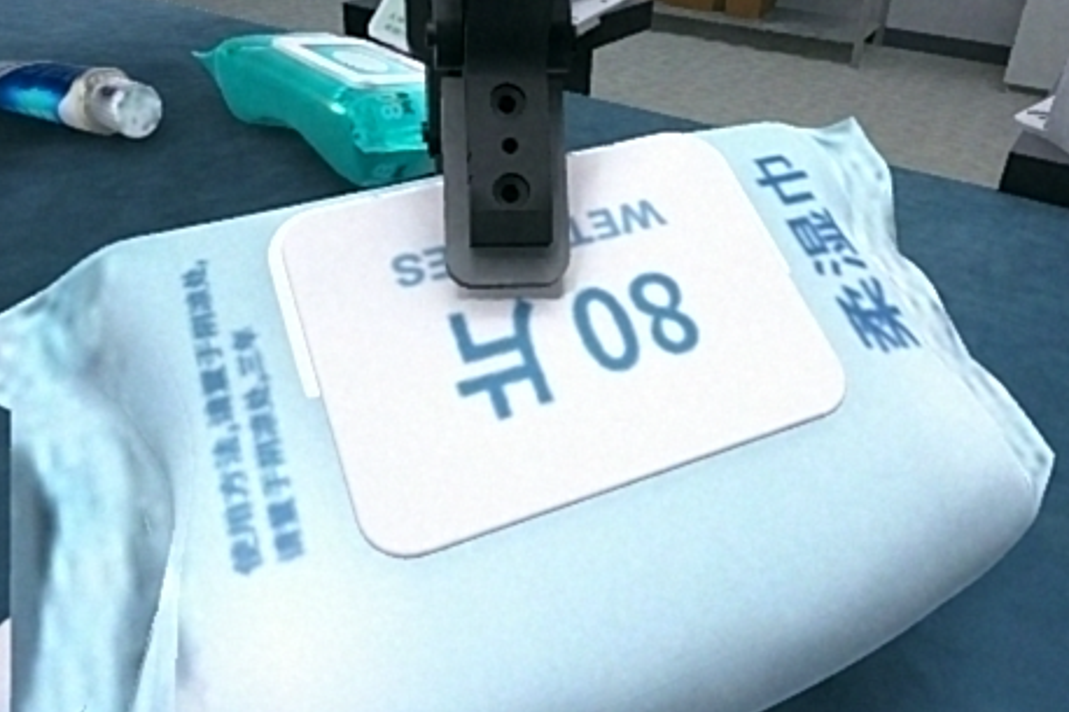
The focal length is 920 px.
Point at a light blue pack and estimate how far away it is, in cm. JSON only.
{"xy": [311, 517], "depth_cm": 14.3}
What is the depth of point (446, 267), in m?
0.166
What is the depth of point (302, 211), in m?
0.183
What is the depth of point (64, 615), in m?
0.149
